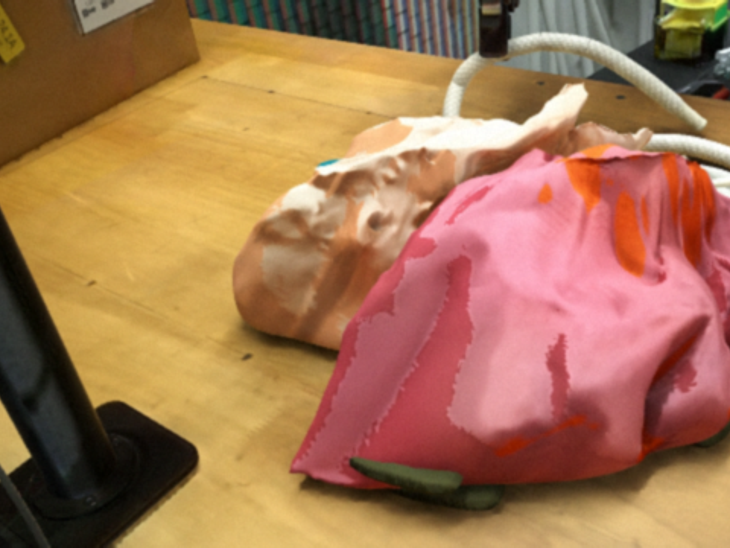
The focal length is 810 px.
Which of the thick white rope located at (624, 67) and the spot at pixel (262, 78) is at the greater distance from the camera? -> Between the thick white rope located at (624, 67) and the spot at pixel (262, 78), the one lying at greater depth is the spot at pixel (262, 78).
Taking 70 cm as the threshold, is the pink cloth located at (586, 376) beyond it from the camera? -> No
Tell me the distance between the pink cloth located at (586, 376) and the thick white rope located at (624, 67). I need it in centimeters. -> The actual distance between the pink cloth located at (586, 376) and the thick white rope located at (624, 67) is close to 34.6 cm.
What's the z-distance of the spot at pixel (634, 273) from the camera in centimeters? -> From the viewpoint of this photo, the spot at pixel (634, 273) is 36.8 cm away.
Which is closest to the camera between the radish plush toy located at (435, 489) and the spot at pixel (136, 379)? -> From the camera's viewpoint, the closer of the radish plush toy located at (435, 489) and the spot at pixel (136, 379) is the radish plush toy located at (435, 489).
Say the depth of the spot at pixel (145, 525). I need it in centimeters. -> The spot at pixel (145, 525) is at a depth of 38.1 cm.
